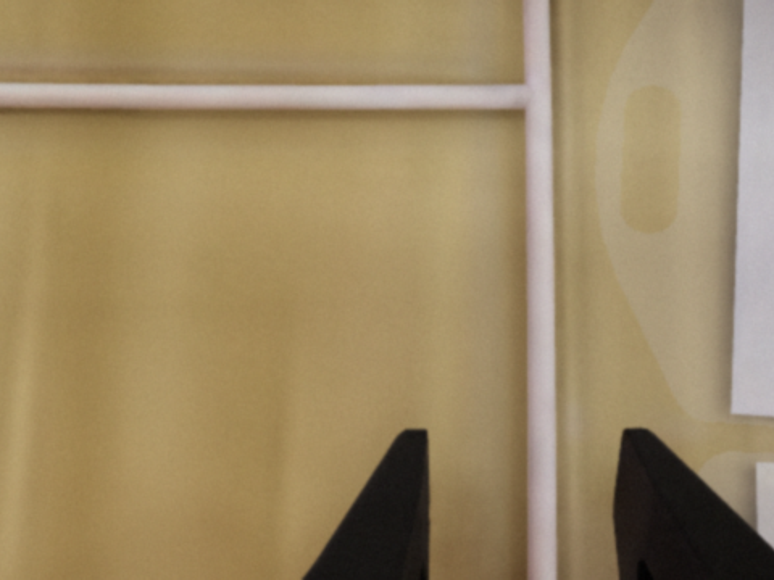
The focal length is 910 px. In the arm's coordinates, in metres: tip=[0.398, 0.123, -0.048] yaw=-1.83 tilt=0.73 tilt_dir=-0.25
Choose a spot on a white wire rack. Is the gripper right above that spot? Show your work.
White wire rack: at (0, 94)
Where the gripper would land: (510, 458)
Gap right in the picture ≈ -0.081 m
Gap up in the picture ≈ 0.056 m
Picture right, in the arm's axes = (cos(yaw), sin(yaw)) = (cos(-1.83), sin(-1.83)) = (-0.256, -0.967)
Picture up, in the arm's axes = (-sin(yaw), cos(yaw)) = (0.967, -0.256)
Move = gap right × picture right + gap up × picture up = -0.081 × (-0.256, -0.967) + 0.056 × (0.967, -0.256) = (0.075, 0.064) m
Target = tip + move = (0.398, 0.123) + (0.075, 0.064) = (0.473, 0.187) m
Length of the move = √(0.075² + 0.064²) = 0.099 m
Lined up (within 0.02 m)? 0.099 ≥ 0.02, so no
